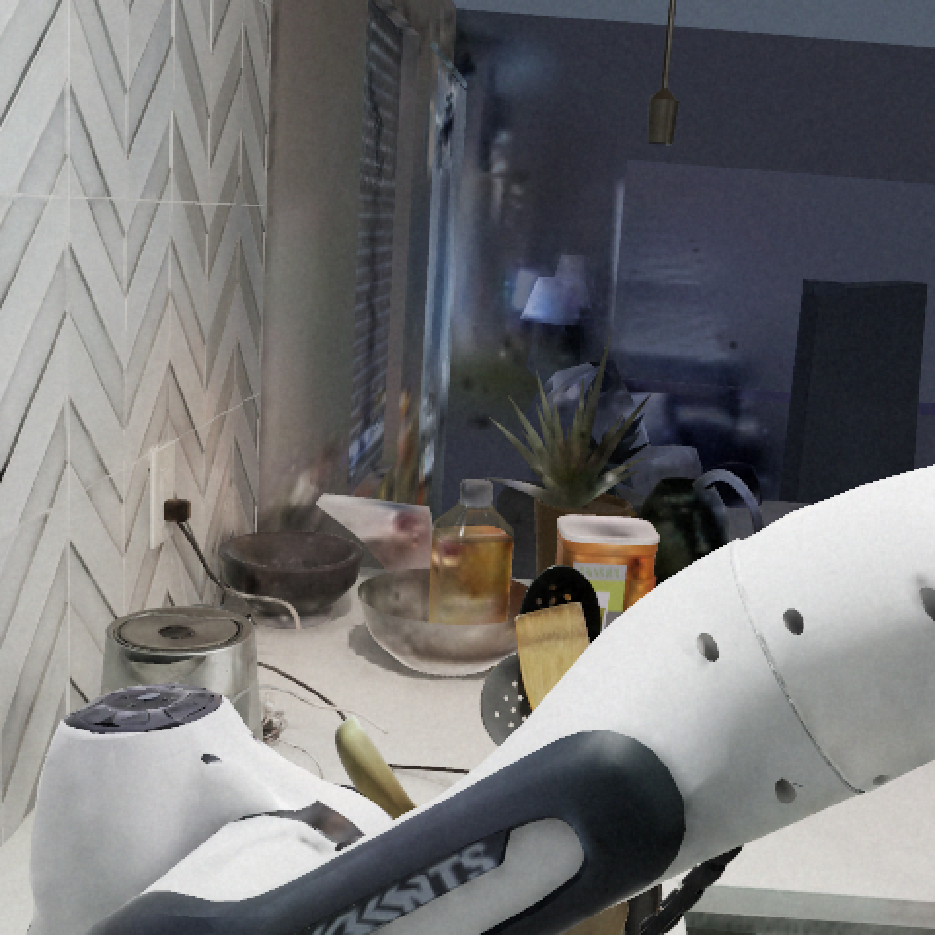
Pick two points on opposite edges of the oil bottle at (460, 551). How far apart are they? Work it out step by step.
True size ≈ 10.8 cm
Edges: (432, 550), (512, 554)
Apparent size = √((512 - 432)² + (554 - 550)²) = 80 px
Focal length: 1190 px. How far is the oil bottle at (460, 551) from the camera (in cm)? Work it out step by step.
Distance from the camera = focal length × true size / apparent size = 1190 × 10.8 / 80 = 160.7 cm
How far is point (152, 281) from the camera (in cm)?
139.3
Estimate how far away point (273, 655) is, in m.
1.631
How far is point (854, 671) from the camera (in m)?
0.419
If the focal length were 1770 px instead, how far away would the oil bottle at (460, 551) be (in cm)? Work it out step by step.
Distance from the camera = focal length × true size / apparent size = 1770 × 10.8 / 80 = 238.9 cm
